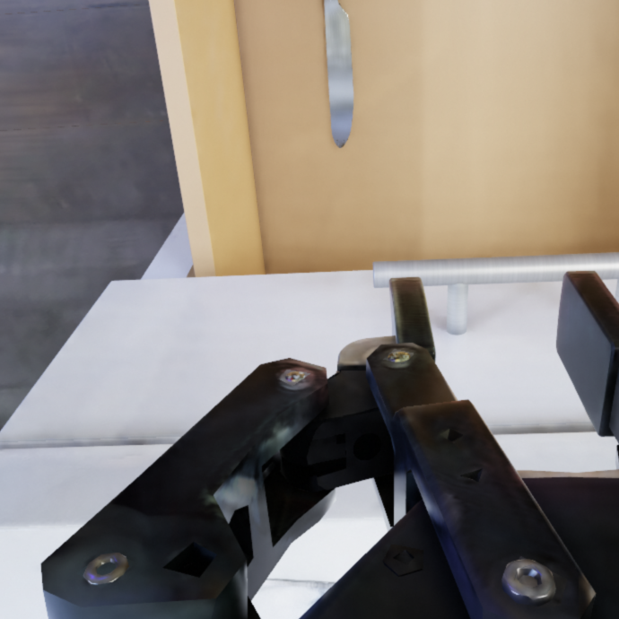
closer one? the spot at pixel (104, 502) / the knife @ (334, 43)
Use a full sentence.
Of the knife @ (334, 43) and the spot at pixel (104, 502), the one nearer the lens is the spot at pixel (104, 502).
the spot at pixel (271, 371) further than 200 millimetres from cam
no
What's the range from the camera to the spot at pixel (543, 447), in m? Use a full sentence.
Seen from the camera, the spot at pixel (543, 447) lies at a depth of 0.22 metres.
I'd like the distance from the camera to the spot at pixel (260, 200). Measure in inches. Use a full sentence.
In this image, the depth of the spot at pixel (260, 200) is roughly 25 inches.
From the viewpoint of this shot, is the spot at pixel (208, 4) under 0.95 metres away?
yes
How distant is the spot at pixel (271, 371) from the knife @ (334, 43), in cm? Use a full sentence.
A string stretched from the knife @ (334, 43) to the spot at pixel (271, 371) would measure 49 centimetres.
